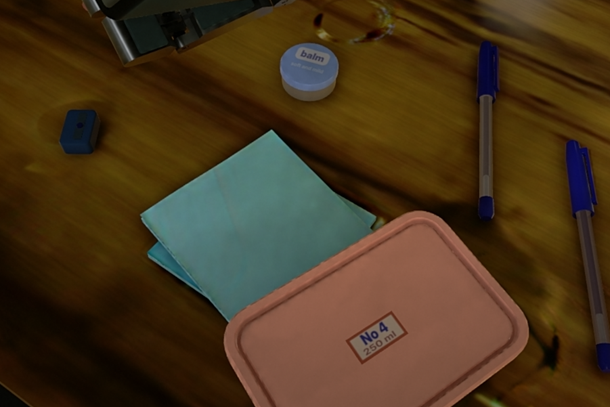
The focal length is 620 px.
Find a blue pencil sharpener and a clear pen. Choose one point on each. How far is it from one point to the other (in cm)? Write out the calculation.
Blue pencil sharpener: at (74, 137), depth: about 36.6 cm
Clear pen: at (606, 353), depth: about 31.3 cm
Difference across the image: about 31.5 cm
Depth difference = 36.6 - 31.3 = 5.3 cm
Distance = sqrt(difference across the image^2 + depth difference^2) = sqrt(31.5^2 + 5.3^2) = 31.9 cm
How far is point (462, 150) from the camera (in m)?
0.392
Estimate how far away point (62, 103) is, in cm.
39.5
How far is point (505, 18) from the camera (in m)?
0.464
